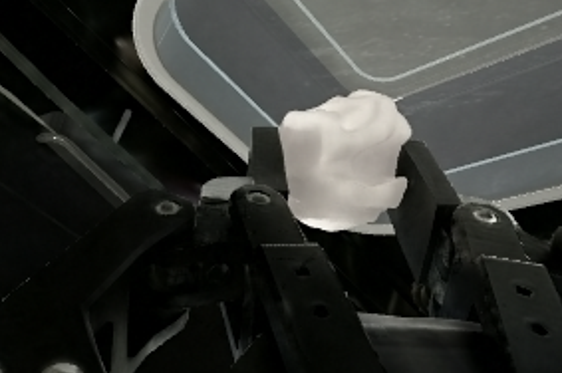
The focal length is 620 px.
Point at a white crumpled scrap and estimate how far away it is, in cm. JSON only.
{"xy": [322, 161], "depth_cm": 15.3}
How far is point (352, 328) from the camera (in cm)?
8.7
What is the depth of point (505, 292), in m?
0.098
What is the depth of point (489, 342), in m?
0.093
